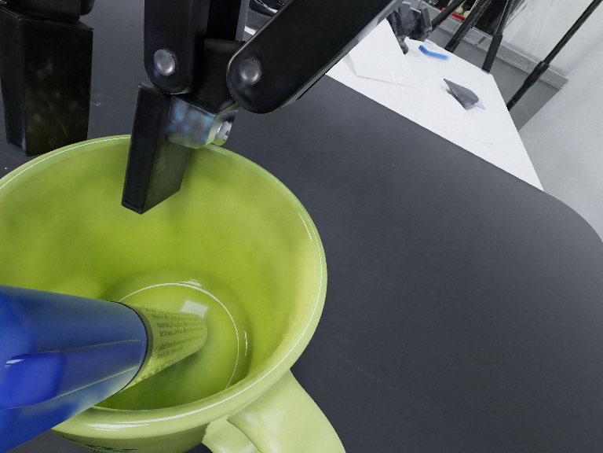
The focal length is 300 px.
Depth reading at the whiteboard marker @ (177, 327)?
A) 3 inches B) 2 inches
=> A)
Relative to the camera, is the point at (539, 134) nearer than the point at (324, 115)?
A) Yes B) No
=> B)
For this photo, is the point at (550, 3) or the point at (177, 399) closer to the camera?
A) the point at (177, 399) B) the point at (550, 3)
=> A)
I'd like the distance from the camera to the point at (512, 18).
A) 27 inches B) 6 inches C) 13 inches D) 55 inches
=> D)
How far would I have to move to get from the whiteboard marker @ (177, 327) to the point at (550, 3) in a straight line?
A) 75 inches B) 35 inches
=> A)
